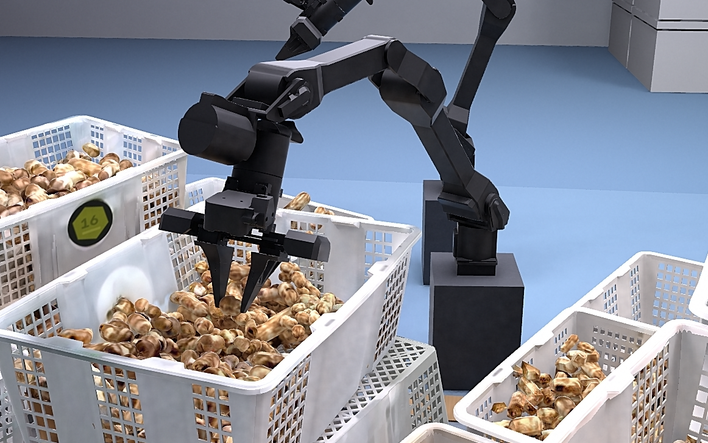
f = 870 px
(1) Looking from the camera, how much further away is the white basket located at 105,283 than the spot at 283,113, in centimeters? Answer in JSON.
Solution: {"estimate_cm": 16.3}
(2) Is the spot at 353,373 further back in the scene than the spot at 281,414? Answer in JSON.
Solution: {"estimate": true}
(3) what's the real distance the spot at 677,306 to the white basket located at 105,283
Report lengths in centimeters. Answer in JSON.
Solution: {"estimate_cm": 100.6}
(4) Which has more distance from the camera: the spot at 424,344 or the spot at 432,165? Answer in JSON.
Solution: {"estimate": "spot at 432,165"}
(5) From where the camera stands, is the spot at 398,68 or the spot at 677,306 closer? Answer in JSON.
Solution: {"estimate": "spot at 398,68"}
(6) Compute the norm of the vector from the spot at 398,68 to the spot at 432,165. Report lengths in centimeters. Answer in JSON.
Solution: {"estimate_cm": 156.6}
